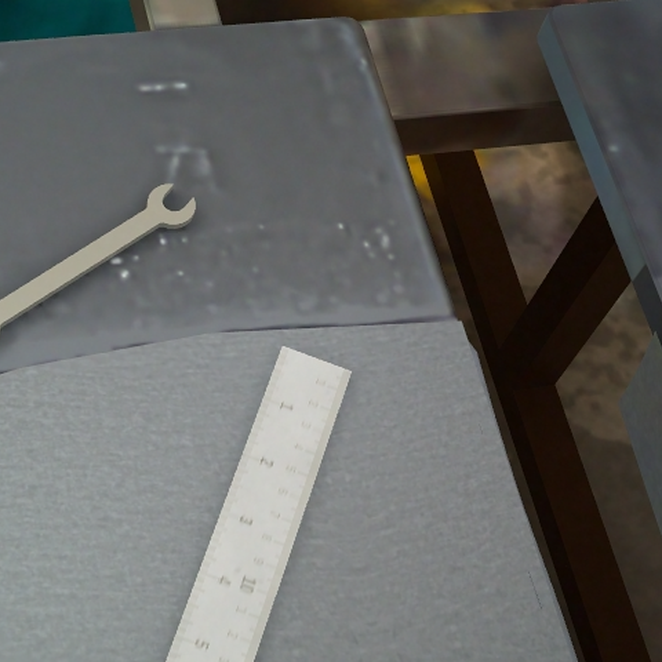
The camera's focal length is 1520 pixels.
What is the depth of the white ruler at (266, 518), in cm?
57.7
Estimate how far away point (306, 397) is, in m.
0.600
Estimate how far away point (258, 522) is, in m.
0.571
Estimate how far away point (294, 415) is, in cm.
59.5
